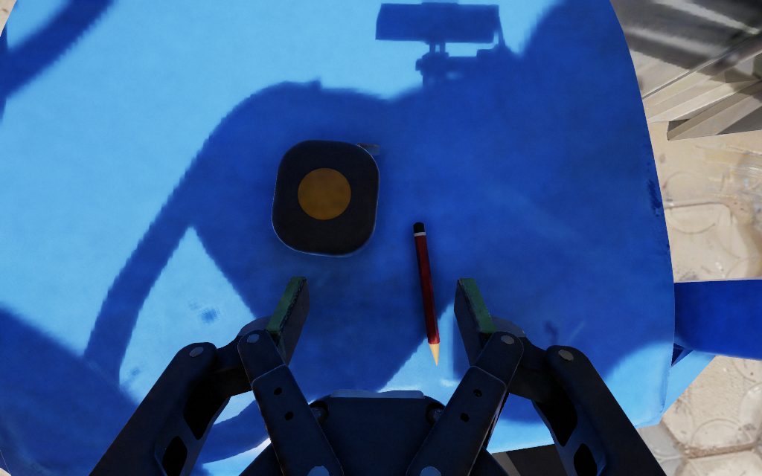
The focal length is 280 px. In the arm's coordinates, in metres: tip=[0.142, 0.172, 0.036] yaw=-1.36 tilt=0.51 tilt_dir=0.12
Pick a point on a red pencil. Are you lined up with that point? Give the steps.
Red pencil: pixel (423, 252)
Spot straight below the gripper: (380, 276)
Error right in the picture ≈ 0.027 m
Error up in the picture ≈ 0.017 m
Picture right, in the arm's axes = (cos(yaw), sin(yaw)) = (cos(-1.36), sin(-1.36)) = (0.209, -0.978)
Picture up, in the arm's axes = (-sin(yaw), cos(yaw)) = (0.978, 0.209)
Move = error right × picture right + error up × picture up = 0.027 × (0.209, -0.978) + 0.017 × (0.978, 0.209) = (0.022, -0.023) m
Goal = tip + move = (0.142, 0.172) + (0.022, -0.023) = (0.164, 0.149) m
Length of the move = √(0.022² + (-0.023)²) = 0.032 m
Lined up (within 0.02 m)? 0.032 ≥ 0.02, so no
